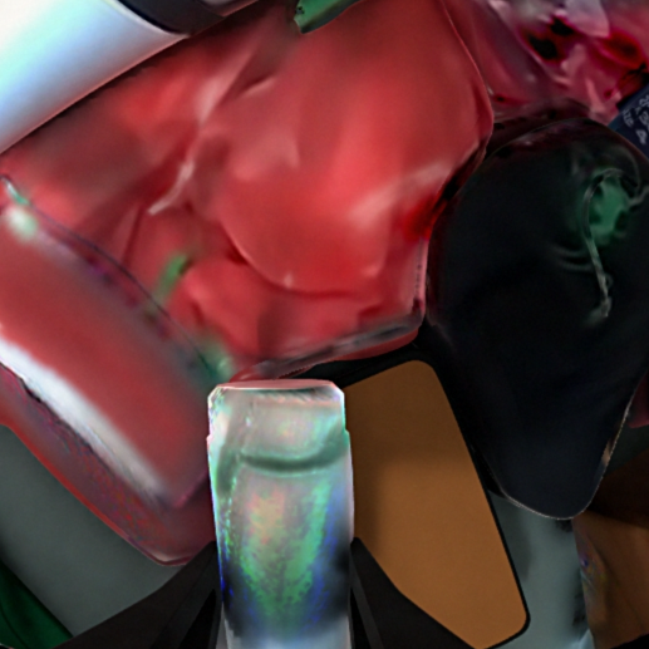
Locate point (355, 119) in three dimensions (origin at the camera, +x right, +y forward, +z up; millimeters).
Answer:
(9, 113, 59)

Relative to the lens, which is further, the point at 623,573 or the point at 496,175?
the point at 623,573

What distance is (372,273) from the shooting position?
12.9 cm

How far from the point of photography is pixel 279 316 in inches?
5.29

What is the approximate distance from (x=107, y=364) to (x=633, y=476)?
0.736 ft

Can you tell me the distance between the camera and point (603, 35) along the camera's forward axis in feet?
0.285

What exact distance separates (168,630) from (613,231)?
13.5 cm

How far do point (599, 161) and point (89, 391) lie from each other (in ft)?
0.570

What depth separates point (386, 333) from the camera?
0.138 meters

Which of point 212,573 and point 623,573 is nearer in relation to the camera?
point 212,573

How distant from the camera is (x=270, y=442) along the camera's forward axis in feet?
0.313

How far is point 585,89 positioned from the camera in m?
0.101

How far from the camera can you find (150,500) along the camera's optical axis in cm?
13.8

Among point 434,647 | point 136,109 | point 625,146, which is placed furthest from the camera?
point 136,109

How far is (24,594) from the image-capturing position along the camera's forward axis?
0.456ft

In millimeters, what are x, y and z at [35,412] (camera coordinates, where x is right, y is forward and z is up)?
(-108, 132, -35)

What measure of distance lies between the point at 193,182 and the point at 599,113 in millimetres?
141
